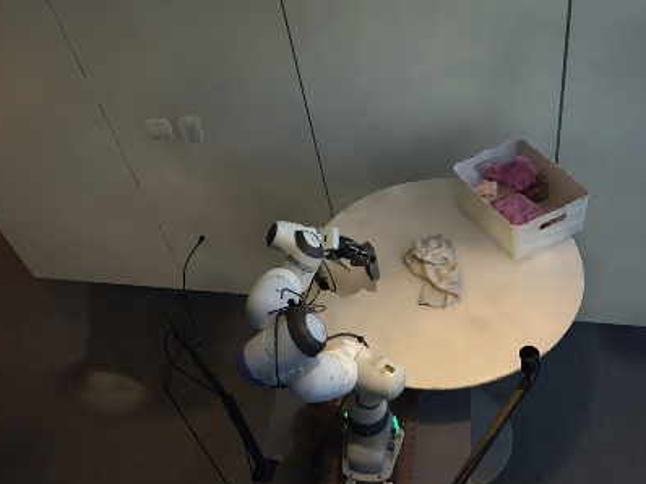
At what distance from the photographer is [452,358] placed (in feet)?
5.993

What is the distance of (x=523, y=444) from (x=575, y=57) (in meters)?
1.613

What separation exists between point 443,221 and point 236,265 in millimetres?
1557

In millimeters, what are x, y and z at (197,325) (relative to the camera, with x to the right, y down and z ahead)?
(-698, 464, 3563)

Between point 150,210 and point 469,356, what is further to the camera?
point 150,210

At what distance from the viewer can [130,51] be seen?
2622mm

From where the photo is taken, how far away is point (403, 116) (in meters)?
2.510

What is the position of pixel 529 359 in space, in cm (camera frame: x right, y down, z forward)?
(45.5, 25.8, 138.9)

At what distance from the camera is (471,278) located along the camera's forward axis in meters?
2.024

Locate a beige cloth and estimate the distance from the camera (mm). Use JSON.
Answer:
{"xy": [445, 272], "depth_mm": 2027}

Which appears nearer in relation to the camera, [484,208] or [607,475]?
[484,208]

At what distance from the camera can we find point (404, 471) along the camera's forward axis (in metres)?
1.817

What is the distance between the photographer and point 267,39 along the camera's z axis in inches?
95.21

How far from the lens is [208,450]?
9.845 feet

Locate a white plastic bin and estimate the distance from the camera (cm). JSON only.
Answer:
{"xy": [512, 237], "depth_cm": 197.6}

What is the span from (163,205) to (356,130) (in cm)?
118.9

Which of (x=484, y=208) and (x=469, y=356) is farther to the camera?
(x=484, y=208)

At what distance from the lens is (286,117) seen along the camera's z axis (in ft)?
8.742

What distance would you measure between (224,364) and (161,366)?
1.156 ft
